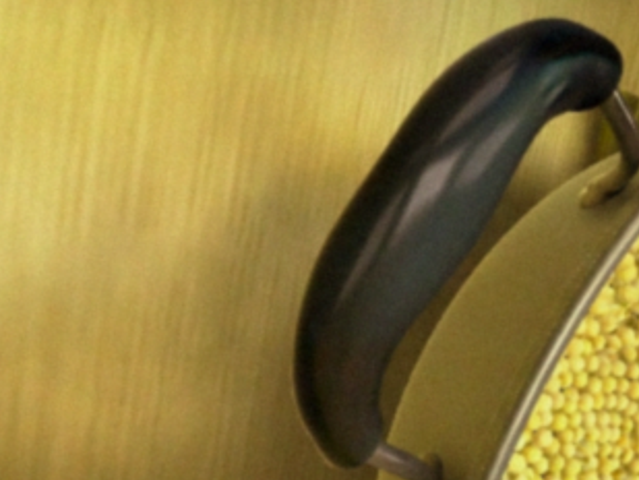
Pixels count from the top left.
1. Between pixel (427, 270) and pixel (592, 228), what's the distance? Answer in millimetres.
about 53 millimeters
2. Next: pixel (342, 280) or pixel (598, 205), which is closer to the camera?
pixel (342, 280)
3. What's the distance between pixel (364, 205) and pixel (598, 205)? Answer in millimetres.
about 68 millimeters
